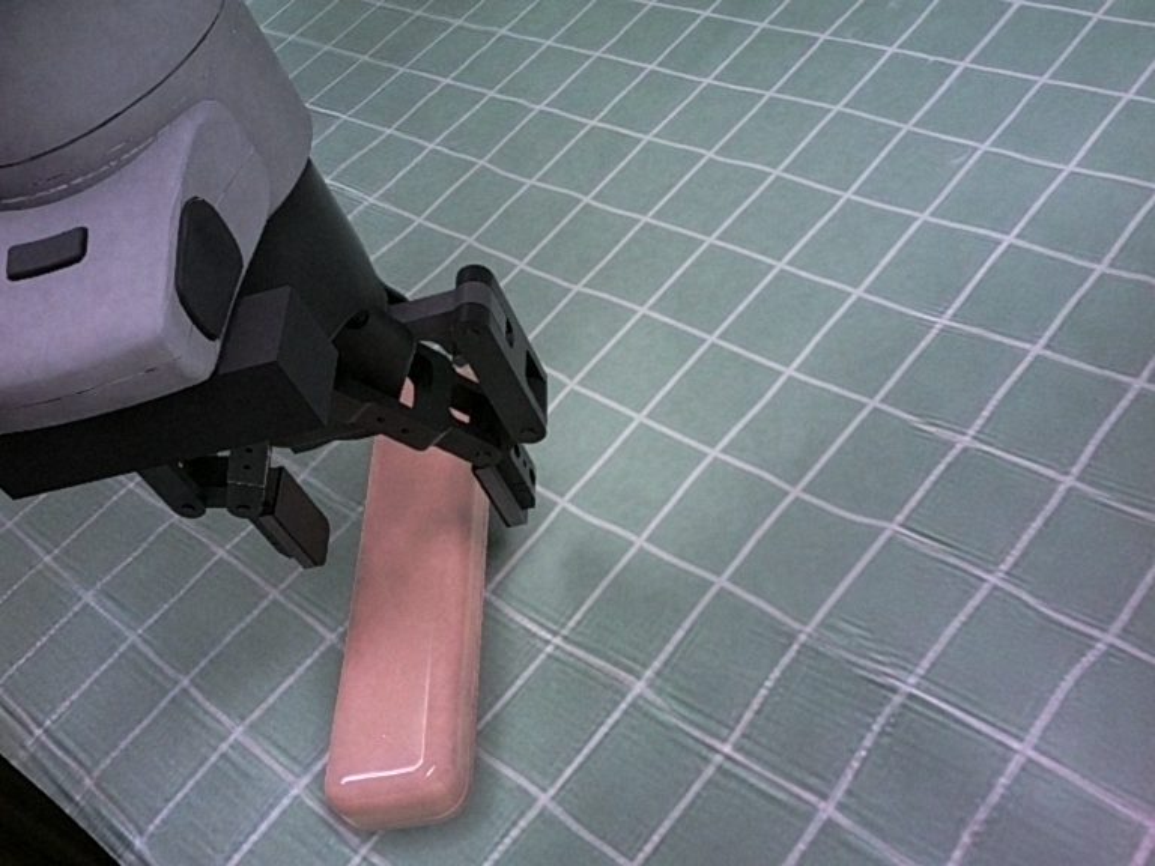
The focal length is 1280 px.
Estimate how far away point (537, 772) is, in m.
0.422
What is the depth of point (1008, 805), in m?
0.362
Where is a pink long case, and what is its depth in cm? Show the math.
Location: (427, 693)
Edges: (347, 627), (474, 645)
Apparent span = sqrt((474 - 347)**2 + (645 - 627)**2) = 128 px
True span ~ 4.6 cm
Distance from the camera = focal length * true span / apparent span = 1280 * 4.6 / 128 = 46.0 cm
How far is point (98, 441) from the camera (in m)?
0.315
